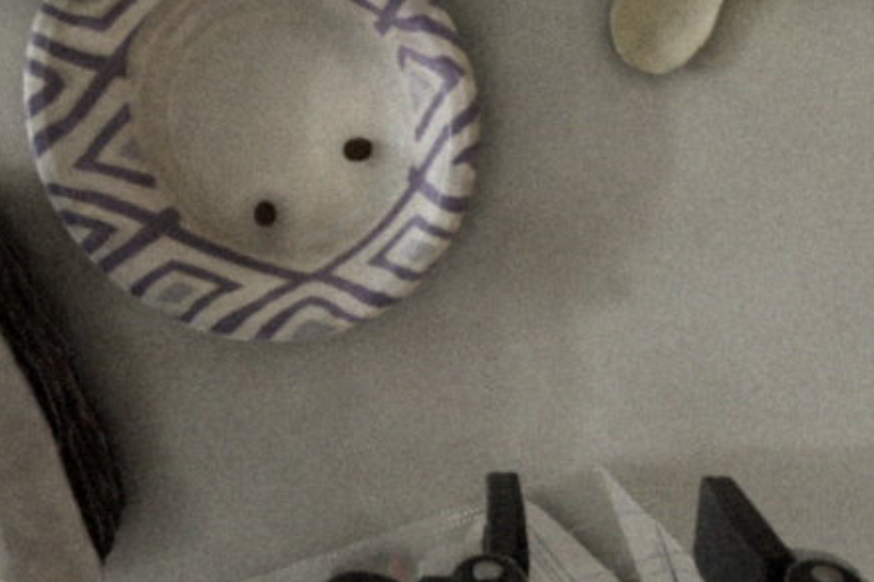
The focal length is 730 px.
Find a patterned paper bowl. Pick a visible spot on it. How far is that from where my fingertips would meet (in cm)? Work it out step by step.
Where the fingertips would meet: pixel (605, 512), depth: about 16.5 cm
Patterned paper bowl: pixel (255, 56), depth: about 27.1 cm
Ahead = object depth - fingertip depth = 27.1 - 16.5 = 10.6 cm
Right of the fingertips: about -11.4 cm
Down from the fingertips: about -14.0 cm
Straight-line distance = sqrt(ahead^2 + right^2 + down^2) = sqrt(10.6^2 + (-11.4)^2 + (-14.0)^2) = 20.9 cm
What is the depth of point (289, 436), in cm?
31.7
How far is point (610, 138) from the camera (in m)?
0.285
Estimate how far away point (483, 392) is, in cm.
31.4
